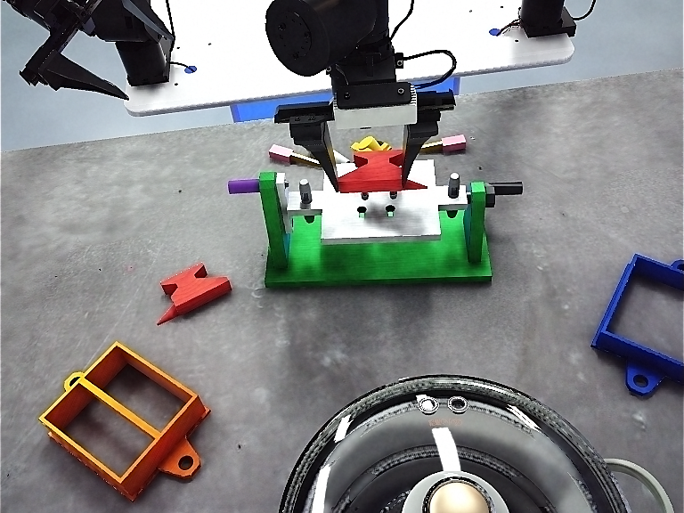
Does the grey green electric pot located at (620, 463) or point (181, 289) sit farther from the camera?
Point (181, 289).
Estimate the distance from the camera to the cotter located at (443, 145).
870 mm.
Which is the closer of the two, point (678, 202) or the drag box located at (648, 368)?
The drag box located at (648, 368).
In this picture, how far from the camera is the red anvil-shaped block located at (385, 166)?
681 mm.
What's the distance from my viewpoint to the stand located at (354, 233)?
682 mm.
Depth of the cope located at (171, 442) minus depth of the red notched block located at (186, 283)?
-115 mm.
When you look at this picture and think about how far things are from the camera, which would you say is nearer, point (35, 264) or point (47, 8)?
Point (47, 8).
